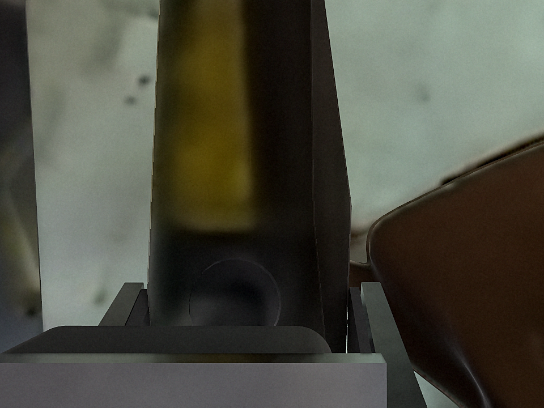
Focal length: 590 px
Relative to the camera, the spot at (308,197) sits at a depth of 0.122 m.
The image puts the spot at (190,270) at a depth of 0.119 m.
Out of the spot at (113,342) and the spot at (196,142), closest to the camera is the spot at (113,342).
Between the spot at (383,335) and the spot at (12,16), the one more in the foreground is the spot at (383,335).
